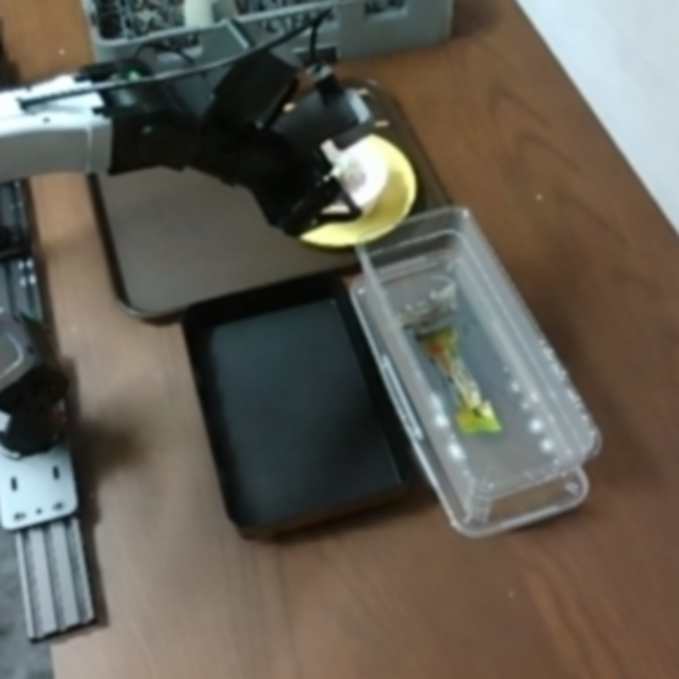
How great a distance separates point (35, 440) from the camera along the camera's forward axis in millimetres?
957

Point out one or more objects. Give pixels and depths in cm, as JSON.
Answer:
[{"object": "clear plastic bin", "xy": [442, 233], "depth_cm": 107.9}, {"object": "black bin", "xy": [291, 380], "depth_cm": 105.7}]

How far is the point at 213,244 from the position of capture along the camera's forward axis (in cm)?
115.6

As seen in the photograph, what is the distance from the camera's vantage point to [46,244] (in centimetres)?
116.1

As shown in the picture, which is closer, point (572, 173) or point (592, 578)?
point (592, 578)

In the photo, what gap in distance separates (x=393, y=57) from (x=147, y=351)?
22.13 inches

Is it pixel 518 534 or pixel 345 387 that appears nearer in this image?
pixel 518 534

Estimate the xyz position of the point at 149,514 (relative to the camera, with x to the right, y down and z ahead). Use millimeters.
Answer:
(-187, 171, 980)

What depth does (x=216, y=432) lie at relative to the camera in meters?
1.02

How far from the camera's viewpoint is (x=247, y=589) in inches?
37.06

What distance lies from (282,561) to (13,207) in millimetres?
544

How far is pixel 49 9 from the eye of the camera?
1395mm

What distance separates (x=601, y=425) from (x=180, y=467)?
1.438 feet

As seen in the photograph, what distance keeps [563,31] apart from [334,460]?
2.263ft

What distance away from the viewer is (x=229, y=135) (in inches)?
30.96

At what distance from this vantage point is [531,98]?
1.29 metres

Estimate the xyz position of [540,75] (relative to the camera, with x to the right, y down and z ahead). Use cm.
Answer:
(27.8, -36.5, 131.9)

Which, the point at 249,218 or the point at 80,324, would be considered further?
the point at 249,218
